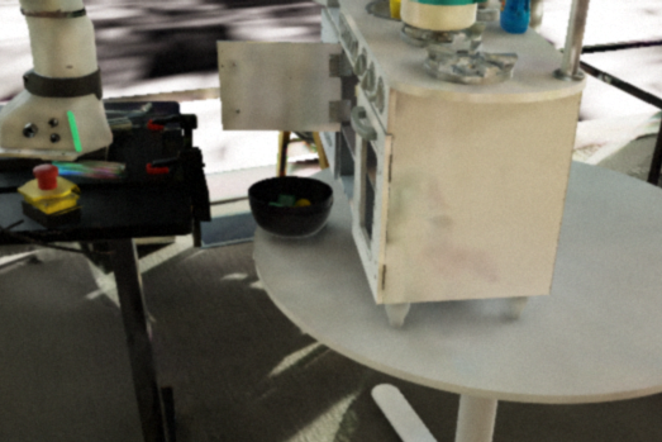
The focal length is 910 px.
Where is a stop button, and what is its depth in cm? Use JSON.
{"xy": [49, 191], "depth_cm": 148.7}
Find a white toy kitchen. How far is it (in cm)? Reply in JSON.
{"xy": [466, 169], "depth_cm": 139.0}
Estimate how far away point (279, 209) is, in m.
1.74
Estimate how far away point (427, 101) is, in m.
1.33
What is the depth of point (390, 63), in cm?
134.3
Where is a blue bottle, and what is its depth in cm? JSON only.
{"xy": [514, 19], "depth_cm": 149.7}
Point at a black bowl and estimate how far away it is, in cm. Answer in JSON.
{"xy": [324, 191], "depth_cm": 185.7}
